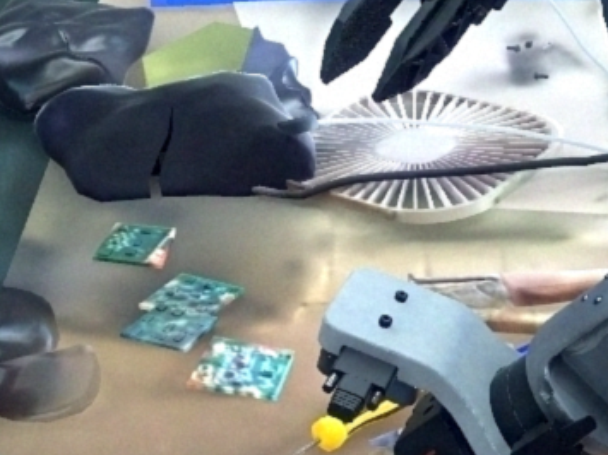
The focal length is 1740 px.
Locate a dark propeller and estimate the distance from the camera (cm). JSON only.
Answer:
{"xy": [65, 384], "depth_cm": 87.0}

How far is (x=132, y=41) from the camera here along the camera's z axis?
4.099ft

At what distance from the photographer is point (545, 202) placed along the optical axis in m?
1.035

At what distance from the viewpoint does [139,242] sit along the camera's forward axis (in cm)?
100.9

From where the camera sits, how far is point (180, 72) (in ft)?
3.929

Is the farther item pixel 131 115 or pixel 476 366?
pixel 131 115

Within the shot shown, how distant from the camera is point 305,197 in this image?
1.049 meters

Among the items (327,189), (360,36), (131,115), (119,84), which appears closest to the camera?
(360,36)

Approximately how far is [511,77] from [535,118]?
0.270 feet

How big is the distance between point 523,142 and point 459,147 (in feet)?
0.128

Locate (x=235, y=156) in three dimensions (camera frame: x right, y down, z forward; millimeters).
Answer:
(-42, -44, 1064)

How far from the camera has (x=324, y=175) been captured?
41.98 inches

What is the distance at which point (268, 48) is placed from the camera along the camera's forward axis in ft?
4.016

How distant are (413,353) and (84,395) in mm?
256

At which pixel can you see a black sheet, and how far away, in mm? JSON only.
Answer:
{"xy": [189, 122], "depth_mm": 1099}

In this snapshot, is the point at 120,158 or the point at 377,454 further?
the point at 120,158

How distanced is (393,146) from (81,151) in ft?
0.647

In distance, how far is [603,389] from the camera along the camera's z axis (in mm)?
639

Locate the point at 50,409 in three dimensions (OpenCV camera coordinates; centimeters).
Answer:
(-12.6, 9.1, 85.9)
